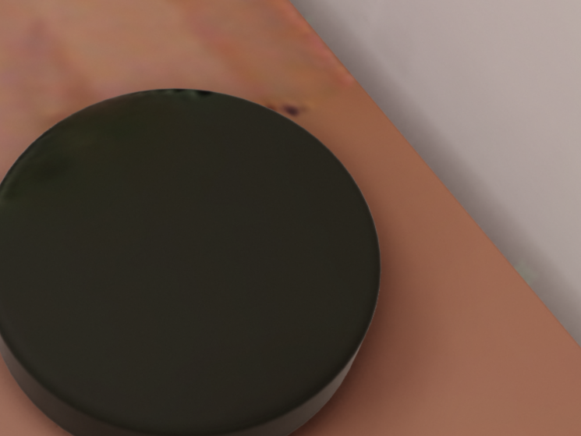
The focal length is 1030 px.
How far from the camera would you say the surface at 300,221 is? It's 30.7 centimeters away.
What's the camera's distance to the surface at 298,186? 31.4 centimeters, roughly.
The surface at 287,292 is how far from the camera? The camera is 29.3 centimeters from the surface at 287,292.
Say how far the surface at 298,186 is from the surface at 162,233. My estimate is 4.6 centimeters.
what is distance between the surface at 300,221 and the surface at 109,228 5.6 centimeters or so.
